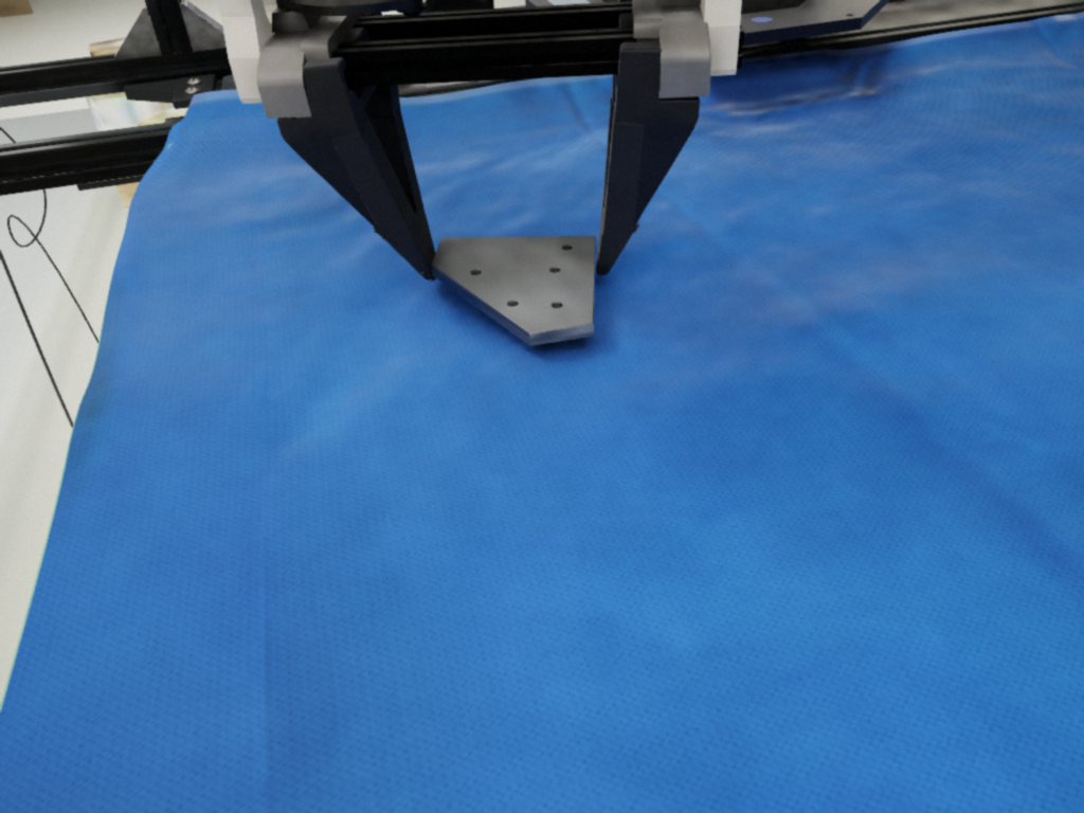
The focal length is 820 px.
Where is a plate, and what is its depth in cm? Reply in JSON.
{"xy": [544, 291], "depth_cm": 28.3}
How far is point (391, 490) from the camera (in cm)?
22.7
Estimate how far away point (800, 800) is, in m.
0.154
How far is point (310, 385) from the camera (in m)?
0.268
